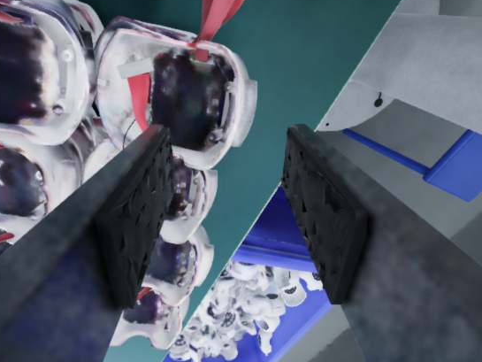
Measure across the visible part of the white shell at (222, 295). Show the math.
True size: about 7.9 cm
Edges: (221, 309), (225, 276)
Apparent size = sqrt((225 - 221)^2 + (309 - 276)^2) = 33 px
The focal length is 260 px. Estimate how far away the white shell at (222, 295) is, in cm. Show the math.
Depth = focal length * true size / apparent size = 260 * 7.9 / 33 = 62.2 cm
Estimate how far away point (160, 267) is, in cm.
24.2
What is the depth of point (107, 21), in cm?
19.8
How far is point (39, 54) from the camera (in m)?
0.146
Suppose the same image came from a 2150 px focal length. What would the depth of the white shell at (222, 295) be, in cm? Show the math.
Depth = focal length * true size / apparent size = 2150 * 7.9 / 33 = 514.7 cm
